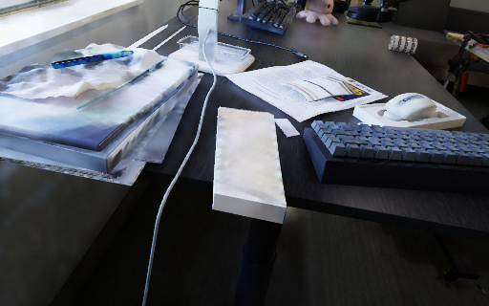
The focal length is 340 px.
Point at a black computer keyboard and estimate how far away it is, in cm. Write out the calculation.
Location: (284, 14)
Opposite edges: (247, 12), (291, 20)
Apparent span = sqrt((291 - 247)**2 + (20 - 12)**2) = 45 px
Physical span ~ 16.2 cm
Depth = focal length * physical span / apparent span = 340 * 16.2 / 45 = 122.4 cm
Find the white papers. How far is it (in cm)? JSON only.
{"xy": [296, 103], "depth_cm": 63.6}
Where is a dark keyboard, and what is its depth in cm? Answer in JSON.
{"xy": [340, 141], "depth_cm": 46.8}
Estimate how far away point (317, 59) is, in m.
0.923
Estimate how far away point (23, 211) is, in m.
0.734
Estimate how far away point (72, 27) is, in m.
0.753
